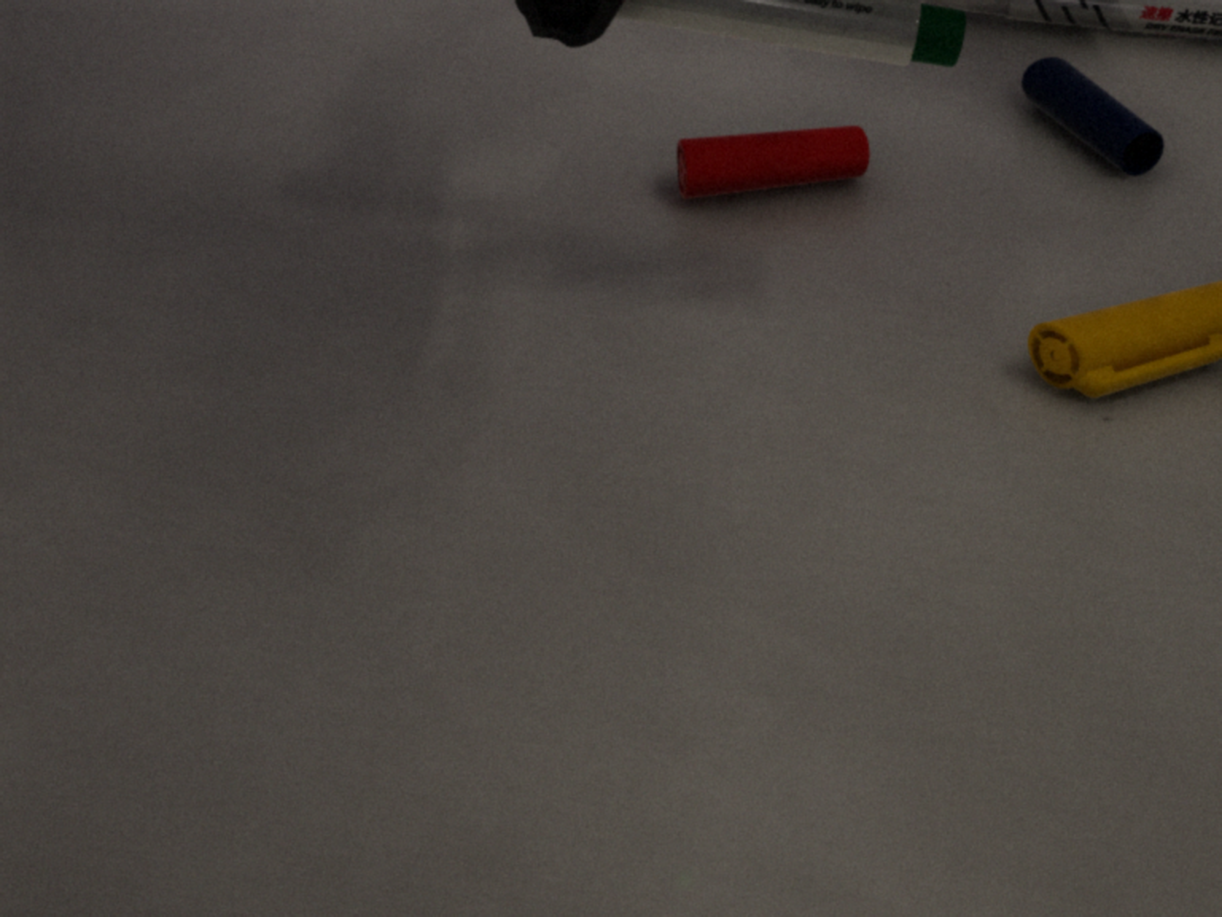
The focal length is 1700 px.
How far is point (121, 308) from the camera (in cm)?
30.1
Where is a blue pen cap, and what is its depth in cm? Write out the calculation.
Location: (1138, 139)
Opposite edges: (1075, 136), (1108, 94)
Span in the image = sqrt((1108 - 1075)^2 + (136 - 94)^2) = 53 px
Physical span ≈ 1.1 cm
Depth = focal length * physical span / span in the image = 1700 * 1.1 / 53 = 35.3 cm
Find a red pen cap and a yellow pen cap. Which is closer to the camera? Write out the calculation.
Red pen cap: pixel (712, 156), depth ≈ 34.1 cm
Yellow pen cap: pixel (1132, 343), depth ≈ 28.9 cm
Depths: 28.9 < 34.1
Closer to the camera: yellow pen cap
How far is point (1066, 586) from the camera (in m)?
0.248
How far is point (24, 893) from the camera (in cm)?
19.2
